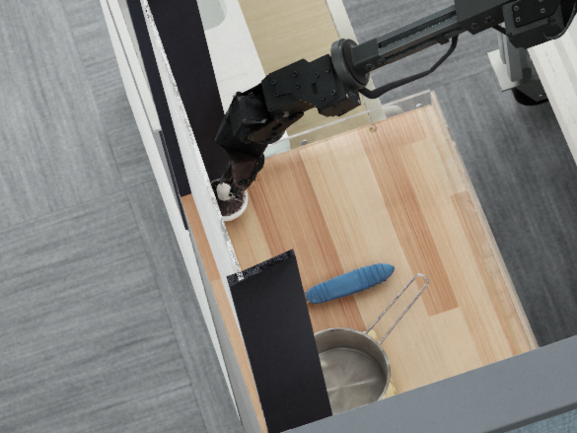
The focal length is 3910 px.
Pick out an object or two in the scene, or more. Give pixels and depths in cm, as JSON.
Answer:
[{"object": "silver metal vessel", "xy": [360, 355], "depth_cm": 373.6}, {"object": "spoon", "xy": [324, 291], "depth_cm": 377.1}]

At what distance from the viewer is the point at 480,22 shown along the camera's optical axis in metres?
3.520

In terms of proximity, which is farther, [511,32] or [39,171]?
[39,171]

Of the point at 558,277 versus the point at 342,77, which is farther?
the point at 558,277

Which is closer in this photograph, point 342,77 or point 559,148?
point 342,77

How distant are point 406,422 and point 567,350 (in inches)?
6.13

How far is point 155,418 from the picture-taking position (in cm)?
433.6

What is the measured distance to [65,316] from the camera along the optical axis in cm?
441.2

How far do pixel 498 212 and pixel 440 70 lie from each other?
202 mm

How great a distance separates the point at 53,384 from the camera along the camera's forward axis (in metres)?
4.371

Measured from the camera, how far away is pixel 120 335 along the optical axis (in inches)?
172.91

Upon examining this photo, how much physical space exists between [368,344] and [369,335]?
1.2 centimetres

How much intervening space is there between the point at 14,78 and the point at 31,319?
0.323 meters

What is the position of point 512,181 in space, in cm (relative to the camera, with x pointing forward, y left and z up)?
(443.3, -25.3, 3.9)

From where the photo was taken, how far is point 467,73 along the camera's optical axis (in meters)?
4.510

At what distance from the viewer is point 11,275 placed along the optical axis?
14.587ft

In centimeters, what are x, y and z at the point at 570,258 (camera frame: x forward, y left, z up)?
(437.6, -31.5, -4.7)

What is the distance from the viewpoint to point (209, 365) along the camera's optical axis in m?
4.361
